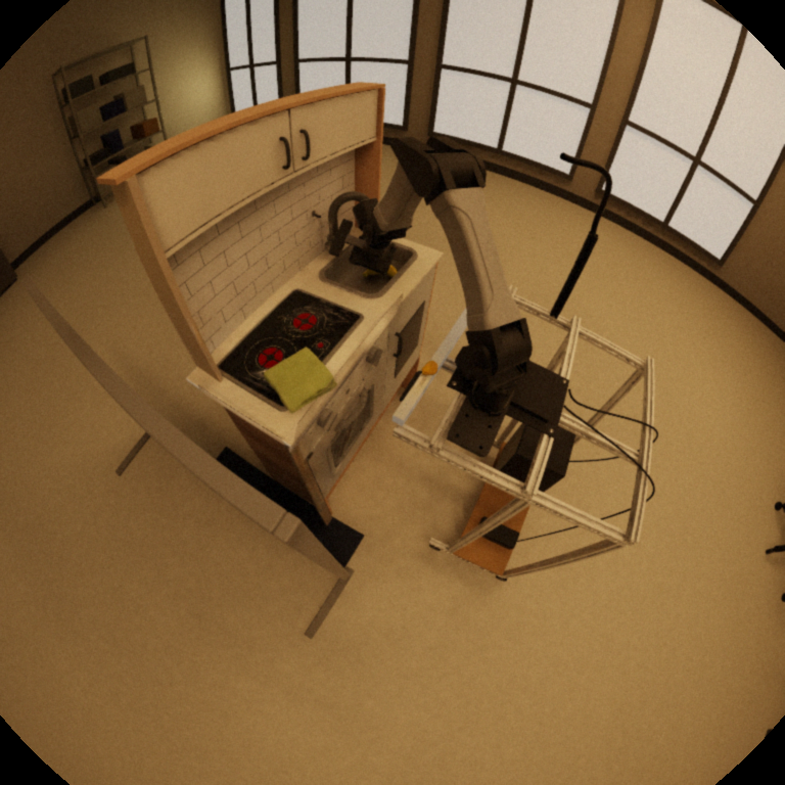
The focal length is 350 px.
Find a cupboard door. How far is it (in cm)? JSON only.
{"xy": [343, 117], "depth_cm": 55.8}
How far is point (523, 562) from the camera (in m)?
1.089
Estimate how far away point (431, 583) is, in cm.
104.6
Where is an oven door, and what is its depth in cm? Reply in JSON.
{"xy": [330, 450], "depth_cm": 79.6}
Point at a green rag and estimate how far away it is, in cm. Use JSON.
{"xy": [285, 377], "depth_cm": 62.5}
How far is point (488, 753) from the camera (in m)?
0.687
